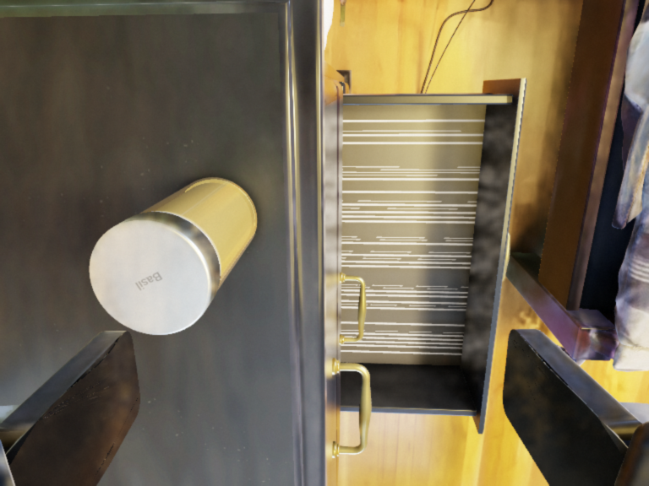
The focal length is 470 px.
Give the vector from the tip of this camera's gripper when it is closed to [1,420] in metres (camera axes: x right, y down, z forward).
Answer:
(-0.053, 0.004, -0.046)

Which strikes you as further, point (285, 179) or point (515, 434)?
point (515, 434)

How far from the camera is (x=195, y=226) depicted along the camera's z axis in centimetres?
16.9

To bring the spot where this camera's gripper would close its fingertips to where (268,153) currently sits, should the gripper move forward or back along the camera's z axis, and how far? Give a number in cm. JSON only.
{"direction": "forward", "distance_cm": 11.5}

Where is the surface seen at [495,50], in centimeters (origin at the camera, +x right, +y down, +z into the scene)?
(47.5, -53.6, 129.2)

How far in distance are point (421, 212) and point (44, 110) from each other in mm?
705

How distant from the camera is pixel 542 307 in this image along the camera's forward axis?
1.220 m

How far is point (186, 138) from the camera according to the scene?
0.778 feet

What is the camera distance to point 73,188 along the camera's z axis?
0.249 meters

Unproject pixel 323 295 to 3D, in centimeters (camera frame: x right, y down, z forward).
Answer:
(-0.1, 3.0, 26.6)

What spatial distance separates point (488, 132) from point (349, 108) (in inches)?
9.44

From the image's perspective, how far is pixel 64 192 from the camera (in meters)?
0.250

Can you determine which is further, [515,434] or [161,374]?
[515,434]

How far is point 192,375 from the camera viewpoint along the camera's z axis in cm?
28.2

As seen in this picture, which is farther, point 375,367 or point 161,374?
point 375,367

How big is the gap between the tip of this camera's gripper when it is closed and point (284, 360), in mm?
161

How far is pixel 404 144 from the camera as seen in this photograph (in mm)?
827

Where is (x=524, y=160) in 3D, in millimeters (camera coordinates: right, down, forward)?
(594, -245, 1382)

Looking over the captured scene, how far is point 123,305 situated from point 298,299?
11.3 cm

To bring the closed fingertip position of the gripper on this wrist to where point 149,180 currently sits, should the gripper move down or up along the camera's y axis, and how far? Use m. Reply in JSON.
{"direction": "up", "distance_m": 0.058}

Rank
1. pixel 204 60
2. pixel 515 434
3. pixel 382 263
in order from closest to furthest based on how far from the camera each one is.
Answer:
pixel 204 60 → pixel 382 263 → pixel 515 434

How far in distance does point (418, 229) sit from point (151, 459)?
66.0 cm

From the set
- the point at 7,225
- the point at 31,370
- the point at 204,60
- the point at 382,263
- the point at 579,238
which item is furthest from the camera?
the point at 579,238

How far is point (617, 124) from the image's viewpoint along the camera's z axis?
978mm

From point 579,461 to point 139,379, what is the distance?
0.868 ft

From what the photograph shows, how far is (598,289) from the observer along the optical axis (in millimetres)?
1089

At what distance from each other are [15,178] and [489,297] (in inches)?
26.96
